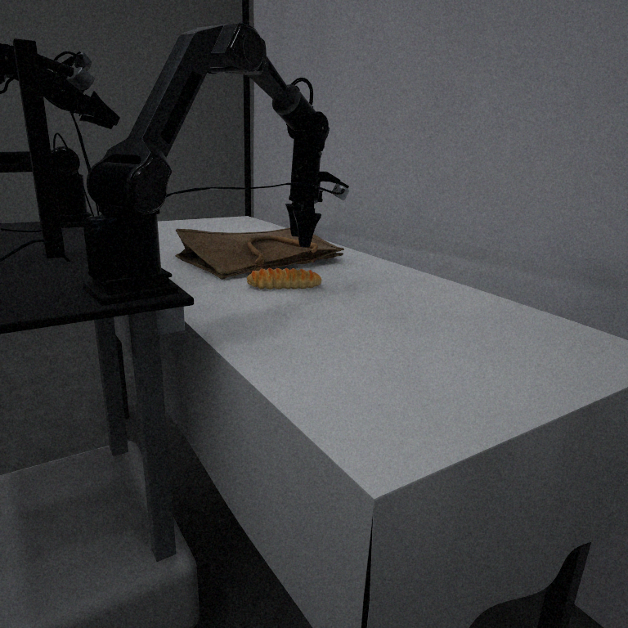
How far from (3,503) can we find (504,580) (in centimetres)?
107.4

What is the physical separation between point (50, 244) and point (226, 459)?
0.483 meters

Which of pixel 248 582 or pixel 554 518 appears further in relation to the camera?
pixel 248 582

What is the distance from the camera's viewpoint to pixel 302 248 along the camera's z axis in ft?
4.220

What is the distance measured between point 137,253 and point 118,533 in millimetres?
694

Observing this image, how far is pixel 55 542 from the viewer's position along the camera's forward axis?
1.032 metres

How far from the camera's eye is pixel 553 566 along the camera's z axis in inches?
27.07

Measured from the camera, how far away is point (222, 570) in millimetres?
1282

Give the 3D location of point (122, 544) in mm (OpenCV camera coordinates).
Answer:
(-397, 477, 1033)

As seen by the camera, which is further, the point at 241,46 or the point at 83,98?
the point at 83,98

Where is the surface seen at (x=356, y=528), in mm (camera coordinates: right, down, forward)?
(43, 213, 496)

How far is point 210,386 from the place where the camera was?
81.0cm

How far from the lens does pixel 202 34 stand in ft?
2.312

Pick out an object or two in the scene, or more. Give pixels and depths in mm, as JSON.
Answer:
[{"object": "long bread", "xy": [255, 278], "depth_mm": 1072}, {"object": "brown bag", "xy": [257, 251], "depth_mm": 1225}]

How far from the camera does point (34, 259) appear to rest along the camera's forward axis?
0.870 metres

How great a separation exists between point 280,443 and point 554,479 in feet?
1.147

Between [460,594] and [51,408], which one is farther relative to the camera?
[51,408]

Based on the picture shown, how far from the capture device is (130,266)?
675 mm
